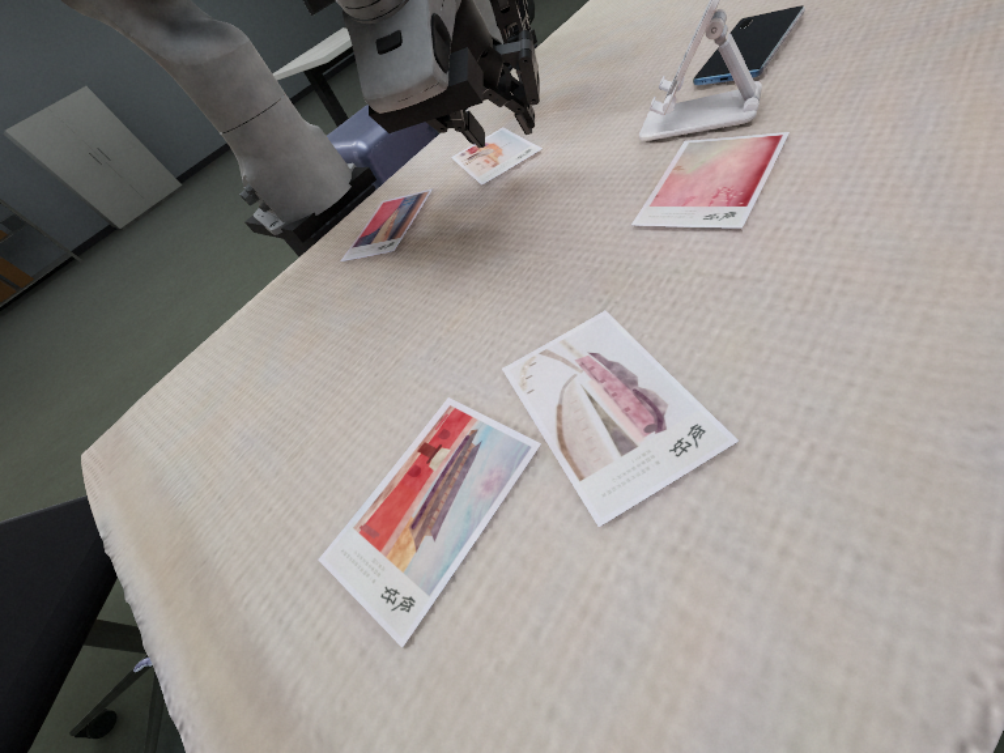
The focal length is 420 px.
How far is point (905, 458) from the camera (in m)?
0.199
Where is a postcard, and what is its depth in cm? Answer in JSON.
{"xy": [511, 148], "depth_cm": 58.0}
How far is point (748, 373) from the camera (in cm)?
25.4
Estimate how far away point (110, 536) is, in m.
0.377
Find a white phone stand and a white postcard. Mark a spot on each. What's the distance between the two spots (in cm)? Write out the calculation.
White phone stand: pixel (686, 122), depth ≈ 44.1 cm
White postcard: pixel (634, 412), depth ≈ 26.1 cm
Offset across the image ≈ 30.9 cm
Depth offset = 44.1 - 26.1 = 18.0 cm
Straight-line distance = √(offset across the image² + depth offset²) = √(30.9² + 18.0²) = 35.8 cm
